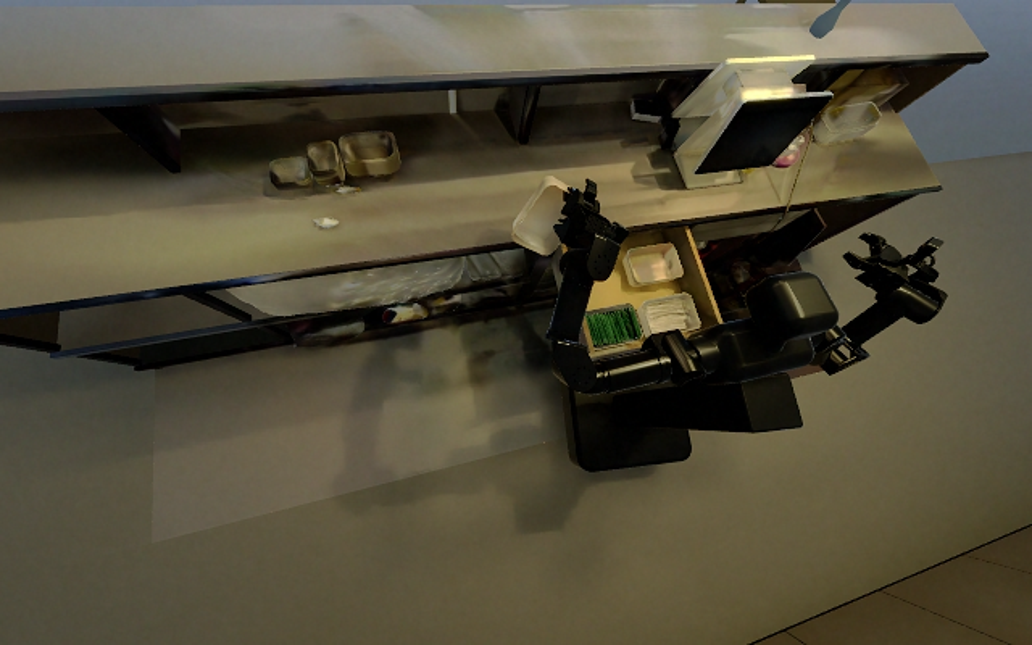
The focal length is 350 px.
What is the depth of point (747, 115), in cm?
109.9
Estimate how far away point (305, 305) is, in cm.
132.4
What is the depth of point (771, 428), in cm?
88.3
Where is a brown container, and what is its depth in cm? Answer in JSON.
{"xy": [374, 149], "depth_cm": 117.7}
